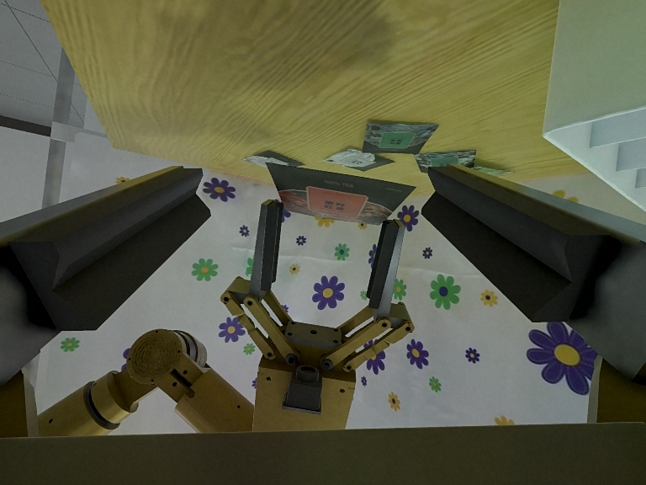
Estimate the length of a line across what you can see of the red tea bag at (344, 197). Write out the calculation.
Real size ~ 7.9 cm
Endpoints: (276, 187), (398, 205)
Size in pixels = sqrt((398 - 276)**2 + (205 - 187)**2) = 123 px
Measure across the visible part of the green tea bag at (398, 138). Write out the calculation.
Real size ~ 7.8 cm
Endpoints: (364, 137), (427, 139)
Size in pixels = sqrt((427 - 364)**2 + (139 - 137)**2) = 63 px
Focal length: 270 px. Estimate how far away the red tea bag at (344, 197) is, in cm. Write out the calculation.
Distance from the camera = focal length * real size / size in pixels = 270 * 7.9 / 123 = 17.3 cm
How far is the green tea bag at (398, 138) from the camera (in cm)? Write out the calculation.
Distance from the camera = focal length * real size / size in pixels = 270 * 7.8 / 63 = 33.4 cm
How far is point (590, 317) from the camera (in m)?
0.05
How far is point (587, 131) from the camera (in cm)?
17.1
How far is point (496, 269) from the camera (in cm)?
6.9
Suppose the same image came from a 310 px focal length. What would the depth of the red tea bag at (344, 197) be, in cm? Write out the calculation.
Distance from the camera = focal length * real size / size in pixels = 310 * 7.9 / 123 = 19.9 cm
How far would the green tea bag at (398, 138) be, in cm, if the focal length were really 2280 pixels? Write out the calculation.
Distance from the camera = focal length * real size / size in pixels = 2280 * 7.8 / 63 = 282.3 cm
